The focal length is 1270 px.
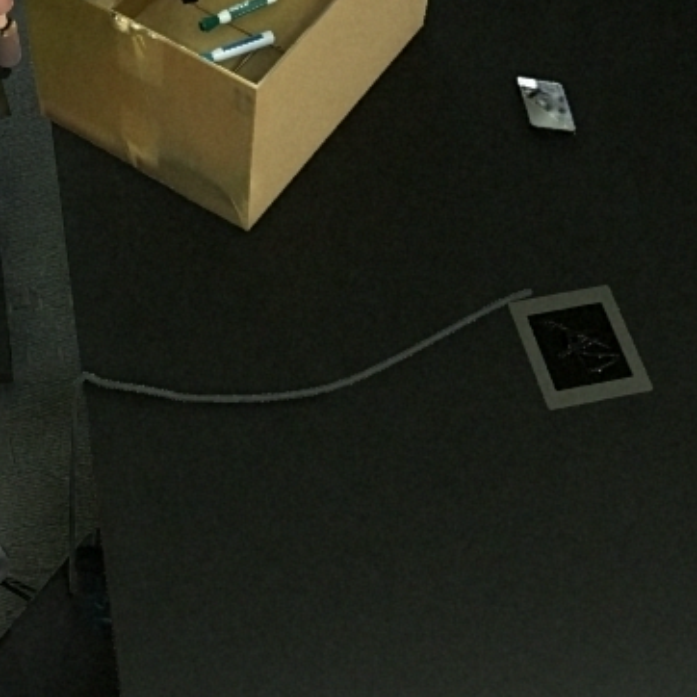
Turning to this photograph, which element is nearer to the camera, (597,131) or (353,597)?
(353,597)

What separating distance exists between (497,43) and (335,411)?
0.67m

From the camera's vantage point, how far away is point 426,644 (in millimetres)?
1415

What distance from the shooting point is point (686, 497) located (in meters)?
1.56

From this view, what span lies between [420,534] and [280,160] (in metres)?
0.52

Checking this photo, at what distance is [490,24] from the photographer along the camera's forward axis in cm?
195.4

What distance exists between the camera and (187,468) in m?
1.50

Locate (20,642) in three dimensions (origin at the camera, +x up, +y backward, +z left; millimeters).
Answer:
(-396, -1658, 443)

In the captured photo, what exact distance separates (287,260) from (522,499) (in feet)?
1.44

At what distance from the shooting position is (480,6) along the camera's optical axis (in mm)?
1971

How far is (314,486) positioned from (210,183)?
430mm

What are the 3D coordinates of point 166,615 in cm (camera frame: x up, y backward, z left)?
(-29.9, -139.6, 20.3)

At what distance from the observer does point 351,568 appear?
145.4 centimetres

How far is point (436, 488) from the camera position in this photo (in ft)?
5.00

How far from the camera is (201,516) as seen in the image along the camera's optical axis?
1468 millimetres

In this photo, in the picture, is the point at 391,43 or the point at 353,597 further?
the point at 391,43

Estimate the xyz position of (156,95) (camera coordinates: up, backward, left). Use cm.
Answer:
(31.1, -159.4, 23.8)

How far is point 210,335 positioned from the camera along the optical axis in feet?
5.27

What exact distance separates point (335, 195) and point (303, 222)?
0.213 feet

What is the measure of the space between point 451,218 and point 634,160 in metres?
0.28
